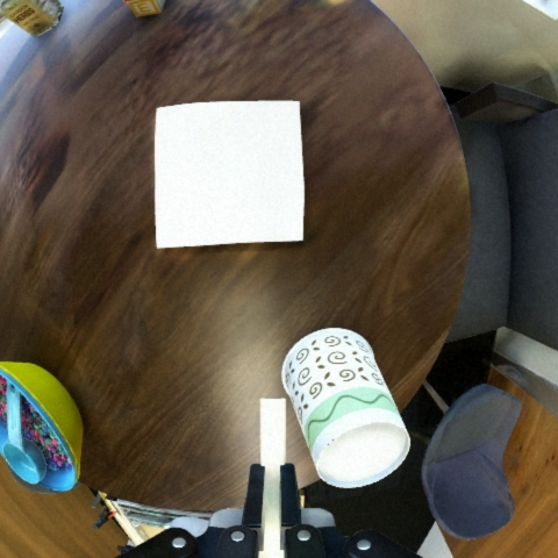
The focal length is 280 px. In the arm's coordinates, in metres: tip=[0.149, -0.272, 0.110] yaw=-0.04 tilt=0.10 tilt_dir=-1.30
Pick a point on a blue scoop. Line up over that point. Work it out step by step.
Blue scoop: at (27, 462)
Spot straight below the gripper: (270, 352)
Gap right in the image ≈ -0.307 m
Gap up in the image ≈ -0.152 m
Image right, in the arm's axes = (cos(yaw), sin(yaw)) = (cos(-0.04), sin(-0.04)) = (0.999, -0.040)
Image up, in the arm's axes = (-sin(yaw), cos(yaw)) = (0.040, 0.999)
Move = gap right * image right + gap up * image up = -0.307 * (0.999, -0.040) + (-0.152) * (0.040, 0.999) = (-0.313, -0.140) m
New position = tip + move = (0.149, -0.272) + (-0.313, -0.140) = (-0.164, -0.412) m
Length of the move = sqrt((-0.313)^2 + (-0.140)^2) = 0.343 m
Lined up before the move (within 0.02 m)? 0.343 >= 0.02, so no
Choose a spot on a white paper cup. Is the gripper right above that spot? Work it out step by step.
White paper cup: at (338, 409)
Spot straight below the gripper: (270, 352)
Gap right in the image ≈ 0.039 m
Gap up in the image ≈ 0.006 m, after correcting for the viewing angle (in raw pixels, the point is below the landing spot)
Image right, in the arm's axes = (cos(yaw), sin(yaw)) = (cos(-0.04), sin(-0.04)) = (0.999, -0.040)
Image up, in the arm's axes = (-sin(yaw), cos(yaw)) = (0.040, 0.999)
Move = gap right * image right + gap up * image up = 0.039 * (0.999, -0.040) + 0.006 * (0.040, 0.999) = (0.039, 0.004) m
New position = tip + move = (0.149, -0.272) + (0.039, 0.004) = (0.188, -0.268) m
Length of the move = sqrt(0.039^2 + 0.004^2) = 0.039 m
Lined up (within 0.02 m)? 0.039 >= 0.02, so no
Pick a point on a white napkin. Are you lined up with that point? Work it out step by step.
White napkin: at (230, 190)
Spot straight below the gripper: (270, 352)
Gap right in the image ≈ -0.031 m
Gap up in the image ≈ 0.139 m
Image right, in the arm's axes = (cos(yaw), sin(yaw)) = (cos(-0.04), sin(-0.04)) = (0.999, -0.040)
Image up, in the arm's axes = (-sin(yaw), cos(yaw)) = (0.040, 0.999)
Move = gap right * image right + gap up * image up = -0.031 * (0.999, -0.040) + 0.139 * (0.040, 0.999) = (-0.025, 0.140) m
New position = tip + move = (0.149, -0.272) + (-0.025, 0.140) = (0.124, -0.132) m
Length of the move = sqrt((-0.025)^2 + 0.140^2) = 0.142 m
Lined up (within 0.02 m)? 0.142 >= 0.02, so no
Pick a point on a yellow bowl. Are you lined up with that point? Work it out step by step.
Yellow bowl: at (40, 388)
Spot straight below the gripper: (270, 352)
Gap right in the image ≈ -0.229 m
Gap up in the image ≈ -0.033 m
Image right, in the arm's axes = (cos(yaw), sin(yaw)) = (cos(-0.04), sin(-0.04)) = (0.999, -0.040)
Image up, in the arm's axes = (-sin(yaw), cos(yaw)) = (0.040, 0.999)
Move = gap right * image right + gap up * image up = -0.229 * (0.999, -0.040) + (-0.033) * (0.040, 0.999) = (-0.230, -0.024) m
New position = tip + move = (0.149, -0.272) + (-0.230, -0.024) = (-0.081, -0.296) m
Length of the move = sqrt((-0.230)^2 + (-0.024)^2) = 0.231 m
Lined up (within 0.02 m)? 0.231 >= 0.02, so no
